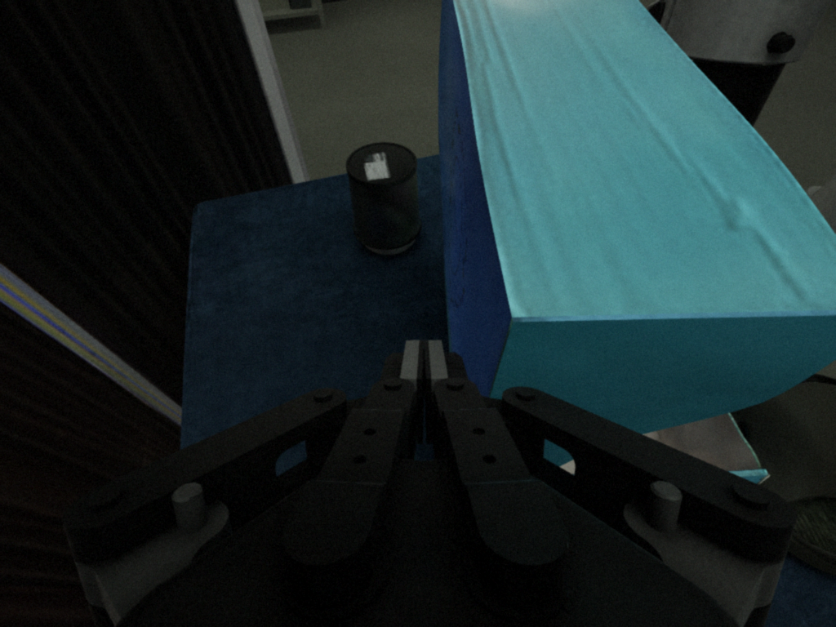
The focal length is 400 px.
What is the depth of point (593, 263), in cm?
10.8
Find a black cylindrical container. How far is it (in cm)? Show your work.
Position in the image: (377, 223)
Edge pixels: (379, 142), (388, 249)
Size in pixels = √((388 − 379)² + (249 − 142)²) = 107 px
Actual size ≈ 12.5 cm
Distance from the camera = focal length × actual size / size in pixels = 400 × 12.5 / 107 = 46.7 cm
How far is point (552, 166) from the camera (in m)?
0.13
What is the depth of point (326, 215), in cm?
57.6
